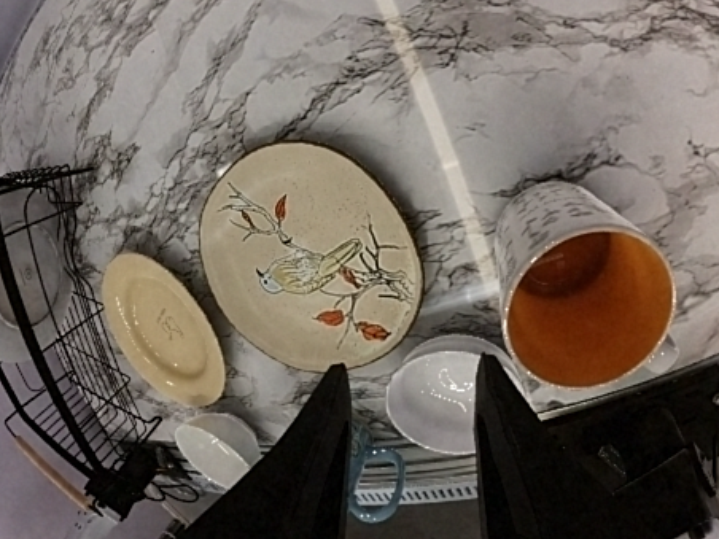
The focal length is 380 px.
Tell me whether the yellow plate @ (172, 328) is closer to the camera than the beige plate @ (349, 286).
no
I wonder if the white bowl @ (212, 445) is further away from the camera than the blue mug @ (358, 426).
yes
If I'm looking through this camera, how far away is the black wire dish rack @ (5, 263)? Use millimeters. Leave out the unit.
258
